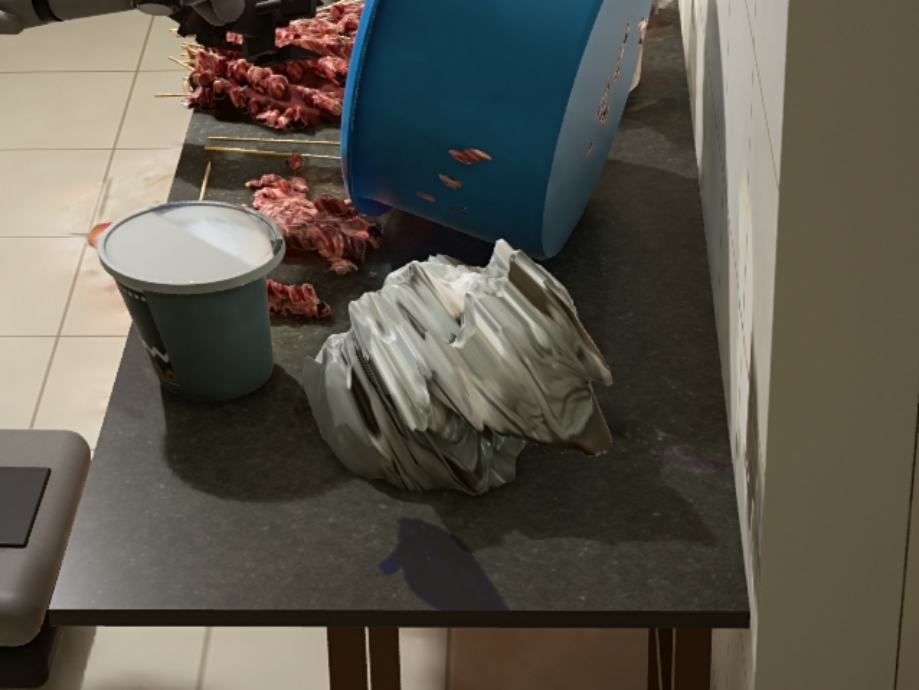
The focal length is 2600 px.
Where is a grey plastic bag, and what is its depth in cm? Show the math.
Pixel: (463, 339)
Edge pixels: (315, 419), (586, 332)
Size in the image = √((586 − 315)² + (419 − 332)²) = 285 px
True size ≈ 32.3 cm
Depth = focal length × true size / size in the image = 2600 × 32.3 / 285 = 294.7 cm
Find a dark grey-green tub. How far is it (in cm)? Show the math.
Pixel: (239, 353)
Edge pixels: (141, 340), (270, 336)
Size in the image = √((270 − 141)² + (340 − 336)²) = 129 px
True size ≈ 15.0 cm
Depth = focal length × true size / size in the image = 2600 × 15.0 / 129 = 302.3 cm
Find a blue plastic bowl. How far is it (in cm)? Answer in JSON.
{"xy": [457, 0], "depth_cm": 302.0}
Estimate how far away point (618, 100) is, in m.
3.34
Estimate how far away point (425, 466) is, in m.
2.83
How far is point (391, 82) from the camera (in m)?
3.06
